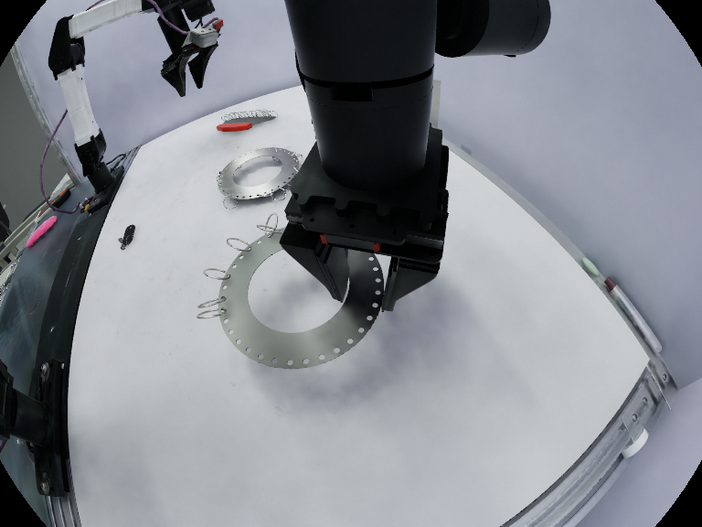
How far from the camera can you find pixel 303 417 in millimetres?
207

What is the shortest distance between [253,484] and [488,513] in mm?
194

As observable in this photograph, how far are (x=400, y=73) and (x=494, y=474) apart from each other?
0.27 meters

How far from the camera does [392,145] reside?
10.7cm

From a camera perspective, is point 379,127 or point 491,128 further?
point 491,128

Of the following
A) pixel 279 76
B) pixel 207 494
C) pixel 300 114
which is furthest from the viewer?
pixel 279 76

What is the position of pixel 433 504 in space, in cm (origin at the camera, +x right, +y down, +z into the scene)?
(6.4, 18.7, 15.1)

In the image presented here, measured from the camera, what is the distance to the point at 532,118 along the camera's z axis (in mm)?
294

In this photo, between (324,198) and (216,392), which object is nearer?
(324,198)

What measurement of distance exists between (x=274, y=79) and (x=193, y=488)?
1.04 meters

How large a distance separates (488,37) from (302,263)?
0.16 metres

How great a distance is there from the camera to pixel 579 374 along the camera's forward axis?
0.640ft

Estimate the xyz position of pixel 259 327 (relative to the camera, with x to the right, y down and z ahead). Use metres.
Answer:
(-0.069, 0.048, 0.198)

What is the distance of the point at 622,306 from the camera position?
23.8 centimetres

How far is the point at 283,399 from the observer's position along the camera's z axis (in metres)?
0.22

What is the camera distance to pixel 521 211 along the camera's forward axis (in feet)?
1.12

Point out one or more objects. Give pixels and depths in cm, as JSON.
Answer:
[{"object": "key holder", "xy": [229, 127], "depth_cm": 58.6}, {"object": "metal disc", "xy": [277, 349], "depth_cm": 18.7}, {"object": "whitish rod", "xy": [651, 338], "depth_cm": 19.3}, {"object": "perforated grey ring", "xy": [287, 164], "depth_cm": 42.3}]

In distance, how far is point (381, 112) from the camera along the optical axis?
0.09m
